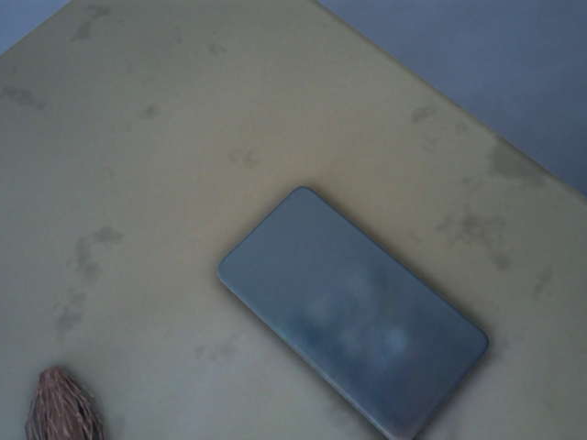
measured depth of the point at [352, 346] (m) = 0.401
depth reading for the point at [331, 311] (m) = 0.410
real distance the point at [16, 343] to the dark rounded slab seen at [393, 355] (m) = 0.237
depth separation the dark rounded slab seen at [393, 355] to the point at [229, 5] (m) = 0.122
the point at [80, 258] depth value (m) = 0.446
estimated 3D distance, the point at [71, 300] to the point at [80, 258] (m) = 0.028
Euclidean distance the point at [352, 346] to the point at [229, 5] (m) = 0.281
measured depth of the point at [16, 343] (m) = 0.426
